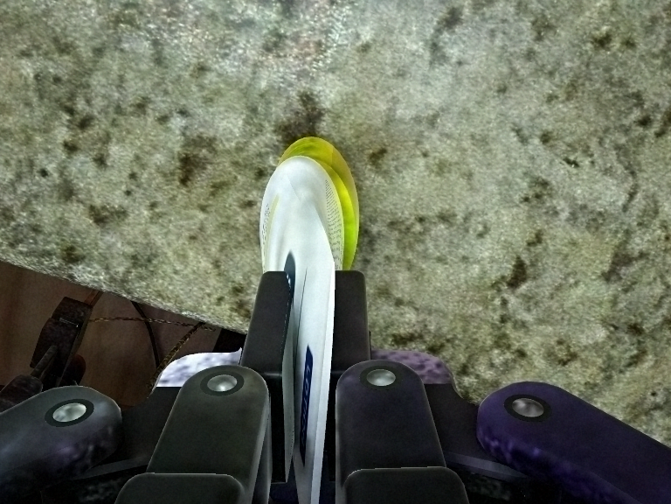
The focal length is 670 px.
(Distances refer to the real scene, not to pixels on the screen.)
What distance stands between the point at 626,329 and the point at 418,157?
0.114 meters

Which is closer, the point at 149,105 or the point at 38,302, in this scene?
the point at 149,105

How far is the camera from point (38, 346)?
1.483 ft

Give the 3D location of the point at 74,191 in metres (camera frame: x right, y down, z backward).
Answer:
(-0.102, -0.024, -0.259)

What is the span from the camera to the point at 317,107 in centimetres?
25.0

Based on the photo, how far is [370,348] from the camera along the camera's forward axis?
107 mm

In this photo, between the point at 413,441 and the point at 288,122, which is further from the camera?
the point at 288,122

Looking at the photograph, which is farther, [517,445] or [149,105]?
[149,105]

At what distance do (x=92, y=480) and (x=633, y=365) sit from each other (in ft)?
0.836

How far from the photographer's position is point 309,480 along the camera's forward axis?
98mm

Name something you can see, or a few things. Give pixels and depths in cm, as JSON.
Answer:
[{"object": "white tube", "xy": [307, 254], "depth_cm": 11.0}]

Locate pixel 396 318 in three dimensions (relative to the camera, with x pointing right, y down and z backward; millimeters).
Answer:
(25, 28, -275)

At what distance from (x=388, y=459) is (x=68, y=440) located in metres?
0.038

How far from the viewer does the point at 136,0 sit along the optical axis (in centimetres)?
23.9

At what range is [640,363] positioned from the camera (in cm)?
28.1

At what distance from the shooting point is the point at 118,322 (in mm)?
1189

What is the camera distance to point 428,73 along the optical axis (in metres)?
0.247

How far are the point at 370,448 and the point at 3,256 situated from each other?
0.238m
